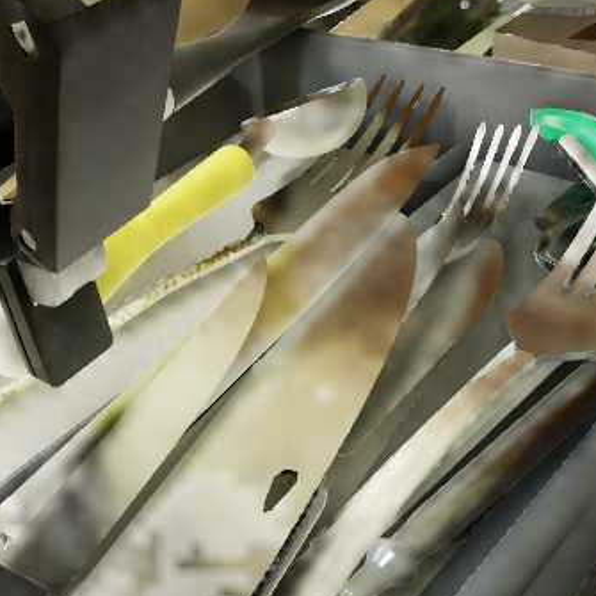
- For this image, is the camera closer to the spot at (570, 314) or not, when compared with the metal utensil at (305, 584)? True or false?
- False.
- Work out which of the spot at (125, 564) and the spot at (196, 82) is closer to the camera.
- The spot at (125, 564).
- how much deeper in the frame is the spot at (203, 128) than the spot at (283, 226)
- Approximately 0.065 meters.
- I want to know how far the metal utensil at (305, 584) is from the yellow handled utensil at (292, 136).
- Approximately 0.173 meters.
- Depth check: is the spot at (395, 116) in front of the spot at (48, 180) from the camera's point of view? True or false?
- False.
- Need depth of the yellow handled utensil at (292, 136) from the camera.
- Approximately 0.322 meters.
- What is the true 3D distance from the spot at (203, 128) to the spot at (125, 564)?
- Approximately 0.235 meters.
